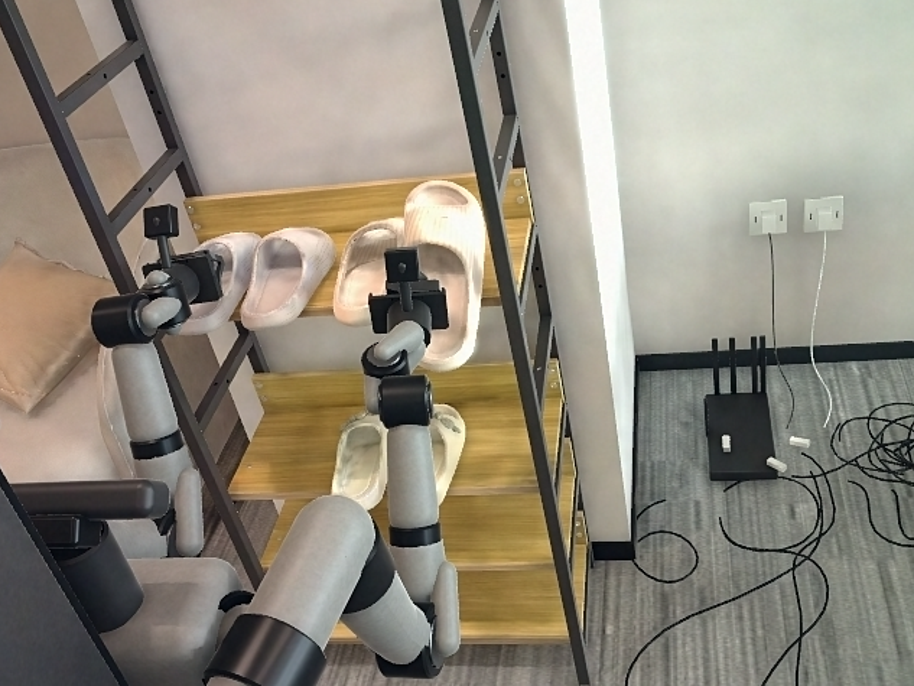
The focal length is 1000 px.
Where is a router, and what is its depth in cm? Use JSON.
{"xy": [744, 435], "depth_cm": 232.3}
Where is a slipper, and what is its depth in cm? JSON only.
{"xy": [293, 278], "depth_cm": 152.0}
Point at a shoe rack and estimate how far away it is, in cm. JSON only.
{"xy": [516, 559], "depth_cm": 176.1}
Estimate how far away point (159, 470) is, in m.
1.250
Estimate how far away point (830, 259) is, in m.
2.378
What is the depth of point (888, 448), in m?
2.260
